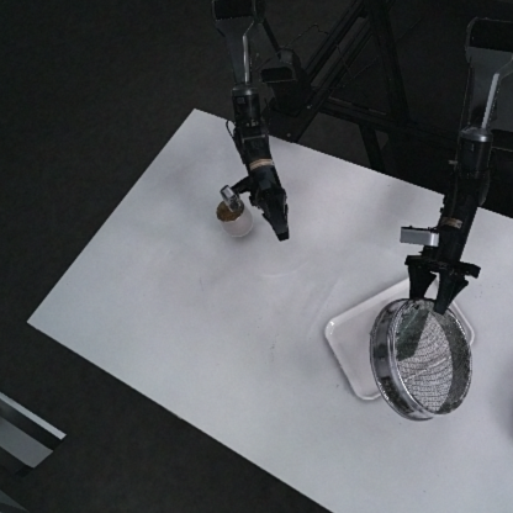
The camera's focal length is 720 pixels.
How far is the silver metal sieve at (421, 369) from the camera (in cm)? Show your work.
Physical span ≈ 20.4 cm
Endpoints: (421, 297), (421, 421)
Span in the image = 421 − 297 = 124 px
Depth = focal length × physical span ÷ span in the image = 720 × 20.4 ÷ 124 = 118.5 cm
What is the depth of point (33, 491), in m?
2.30
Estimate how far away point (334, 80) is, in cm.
184.8
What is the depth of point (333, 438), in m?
1.37
